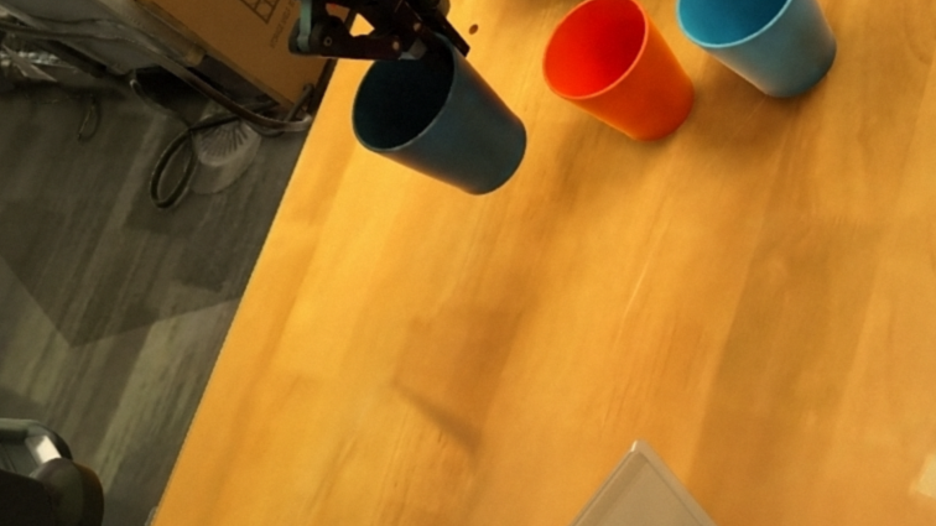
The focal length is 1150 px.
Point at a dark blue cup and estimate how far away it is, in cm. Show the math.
Location: (450, 137)
Endpoints: (395, 161), (485, 81)
Apparent size = sqrt((485 - 395)^2 + (161 - 81)^2) = 120 px
Real size: about 6.9 cm
Distance = focal length * real size / apparent size = 1150 * 6.9 / 120 = 66.1 cm
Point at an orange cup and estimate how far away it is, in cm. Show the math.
Location: (635, 73)
Endpoints: (571, 10), (657, 139)
Apparent size = sqrt((657 - 571)^2 + (139 - 10)^2) = 155 px
Real size: about 10.4 cm
Distance = focal length * real size / apparent size = 1150 * 10.4 / 155 = 77.2 cm
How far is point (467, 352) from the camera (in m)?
0.801
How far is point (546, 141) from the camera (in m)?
0.837
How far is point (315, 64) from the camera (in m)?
2.292
